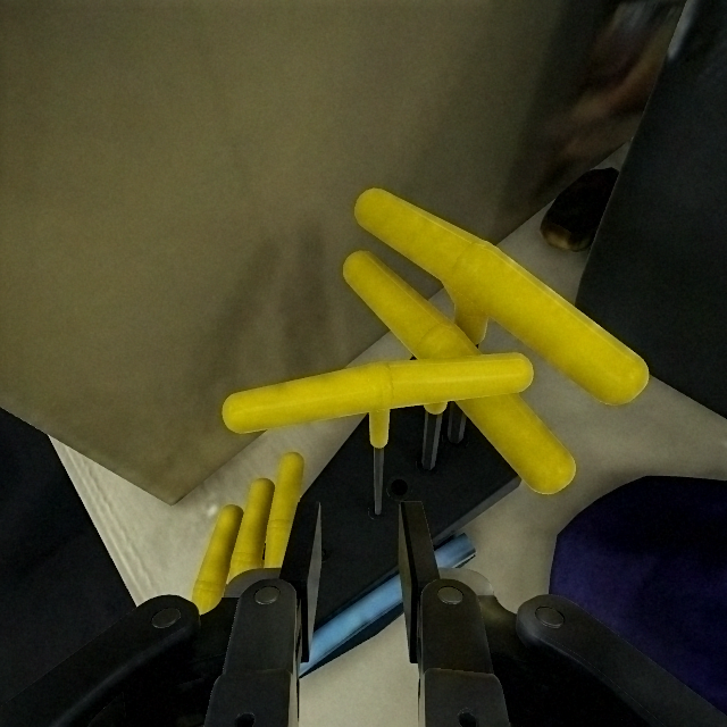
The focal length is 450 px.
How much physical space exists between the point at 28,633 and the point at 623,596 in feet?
4.505

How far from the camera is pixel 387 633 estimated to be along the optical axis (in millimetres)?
278

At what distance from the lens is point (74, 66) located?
0.140m

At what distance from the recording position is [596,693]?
7.6cm

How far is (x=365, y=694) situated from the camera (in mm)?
263

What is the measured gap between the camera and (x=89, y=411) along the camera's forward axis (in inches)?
8.90

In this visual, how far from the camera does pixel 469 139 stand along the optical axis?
0.303m

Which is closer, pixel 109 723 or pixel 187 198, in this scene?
pixel 109 723

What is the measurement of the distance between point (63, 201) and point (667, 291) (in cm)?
34.5

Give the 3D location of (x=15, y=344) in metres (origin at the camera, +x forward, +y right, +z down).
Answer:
(0.180, -0.139, -0.007)

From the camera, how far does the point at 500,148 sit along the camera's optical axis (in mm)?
338

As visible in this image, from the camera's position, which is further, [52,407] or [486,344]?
[486,344]

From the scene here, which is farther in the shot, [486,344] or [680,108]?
[486,344]

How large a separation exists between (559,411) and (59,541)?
1349mm

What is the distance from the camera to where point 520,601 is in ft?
0.924

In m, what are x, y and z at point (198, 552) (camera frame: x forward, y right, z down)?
(0.313, -0.114, 0.130)

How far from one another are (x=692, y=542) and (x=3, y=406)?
0.327 metres

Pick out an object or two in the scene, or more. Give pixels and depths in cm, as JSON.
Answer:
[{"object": "large hex key", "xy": [608, 373], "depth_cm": 13.5}]
